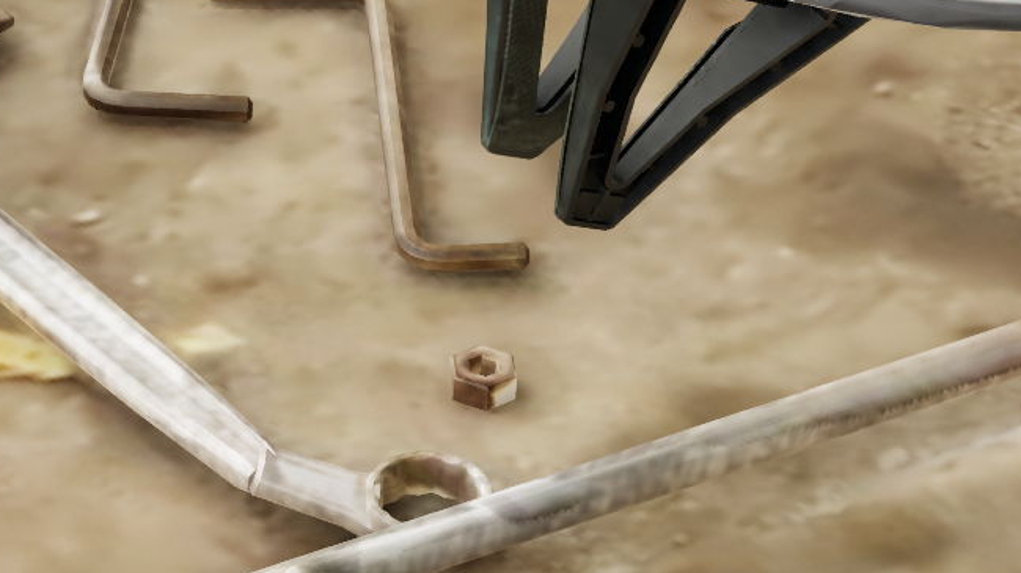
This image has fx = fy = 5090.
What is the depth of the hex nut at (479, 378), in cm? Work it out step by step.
Physical span ≈ 1.4 cm
Endpoints: (449, 378), (516, 378)
Span in pixels = 516 - 449 = 67 px
Depth = focal length × physical span / span in pixels = 5090 × 1.4 / 67 = 106.4 cm
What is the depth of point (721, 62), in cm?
102.0
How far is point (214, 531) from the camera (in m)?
1.009
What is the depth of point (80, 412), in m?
1.037
